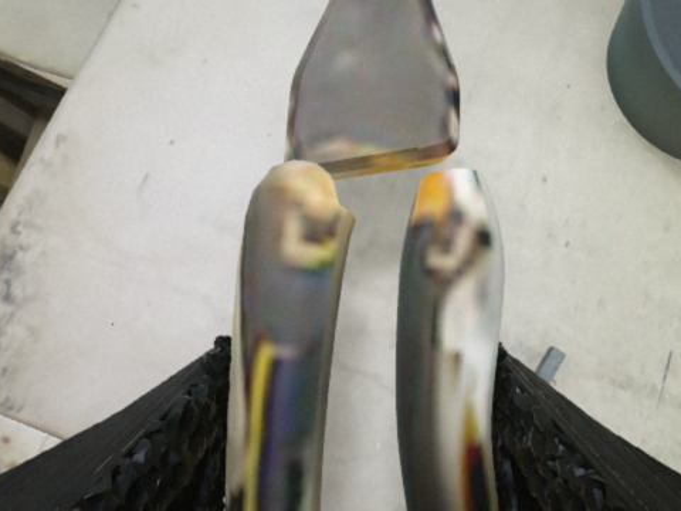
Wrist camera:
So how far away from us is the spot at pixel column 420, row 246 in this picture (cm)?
8.5 cm.
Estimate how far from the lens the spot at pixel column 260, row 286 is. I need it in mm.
82 mm.
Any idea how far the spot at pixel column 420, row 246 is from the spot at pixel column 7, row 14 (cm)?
32.3 cm.
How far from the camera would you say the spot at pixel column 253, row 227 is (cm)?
8.5 cm.
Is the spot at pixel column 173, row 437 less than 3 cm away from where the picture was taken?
No.
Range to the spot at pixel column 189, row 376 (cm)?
7.8 cm.
